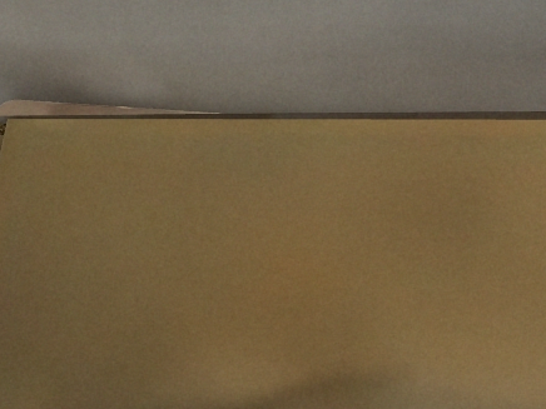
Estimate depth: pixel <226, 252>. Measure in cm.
11.4 cm

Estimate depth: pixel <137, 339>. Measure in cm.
10.6 cm

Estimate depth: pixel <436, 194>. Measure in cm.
11.9 cm

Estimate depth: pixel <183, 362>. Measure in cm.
10.5 cm

